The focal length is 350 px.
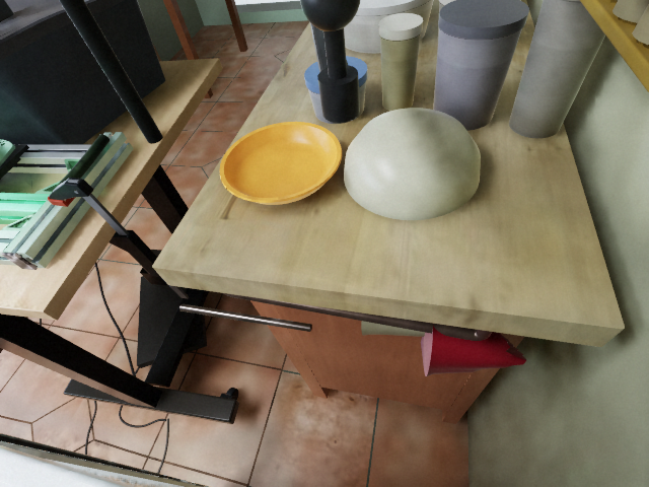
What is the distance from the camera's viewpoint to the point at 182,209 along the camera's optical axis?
3.869 feet

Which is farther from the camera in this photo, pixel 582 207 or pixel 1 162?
pixel 1 162

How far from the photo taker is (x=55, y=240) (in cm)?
52.6

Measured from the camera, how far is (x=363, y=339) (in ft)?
2.267

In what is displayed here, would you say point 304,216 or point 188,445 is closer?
point 304,216

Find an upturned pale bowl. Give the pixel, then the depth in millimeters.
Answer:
(404, 154), 430 millimeters

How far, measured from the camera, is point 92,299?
5.126 ft

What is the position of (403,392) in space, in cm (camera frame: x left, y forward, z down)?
(-20.9, 93.7, 39.5)

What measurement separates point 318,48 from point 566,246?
341 millimetres

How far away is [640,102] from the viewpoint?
1.253ft

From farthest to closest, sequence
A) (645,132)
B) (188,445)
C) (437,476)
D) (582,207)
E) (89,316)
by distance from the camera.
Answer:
(89,316) → (188,445) → (437,476) → (582,207) → (645,132)

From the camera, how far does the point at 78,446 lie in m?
1.184

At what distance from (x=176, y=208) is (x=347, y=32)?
29.36 inches

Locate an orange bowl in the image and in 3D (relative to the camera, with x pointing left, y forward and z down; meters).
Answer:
(259, 160), at (0.104, 0.562, -0.132)

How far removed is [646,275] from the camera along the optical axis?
345 millimetres

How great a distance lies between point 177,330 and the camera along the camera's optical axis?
127.3 cm

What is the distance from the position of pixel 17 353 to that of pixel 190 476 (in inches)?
25.06

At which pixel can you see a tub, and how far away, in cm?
(557,45), 42.2 cm

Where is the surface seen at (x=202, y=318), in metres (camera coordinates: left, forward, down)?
(0.475, 1.368, 0.289)

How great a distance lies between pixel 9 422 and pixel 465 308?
1664mm
